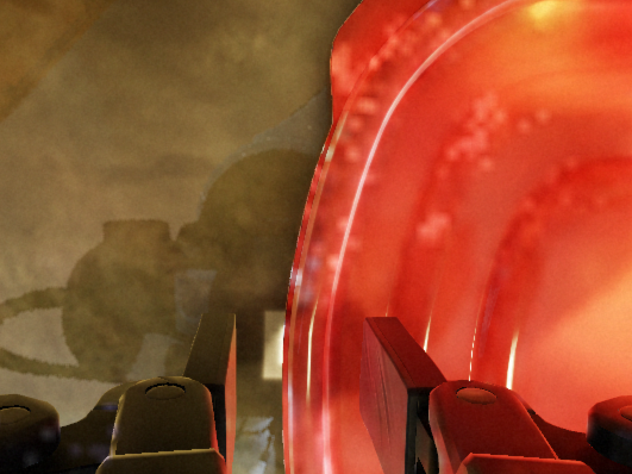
### How far from the camera would you say pixel (475, 248) is (centimetres)? Round it.
I'd say 13 cm.

### What distance separates pixel (412, 47) from pixel (475, 248) (centimetres)? Round it.
Just about 4 cm.

### Depth estimate for pixel (388, 41), please. Report lengths in centimetres. Round it.
The depth is 12 cm.

### Say whether pixel (364, 7) is located less than 8.7 cm from the camera that shot this. Yes or no?
no

### Which object lies further away from the lens, pixel (452, 393) or pixel (625, 173)?
It's pixel (625, 173).

### How far does pixel (412, 47) lie from the point of view of this shot (centimetres)? Round it.
About 11 cm from the camera.

### Pixel (624, 370) — depth (centimetres)? Round it.
Approximately 13 cm.

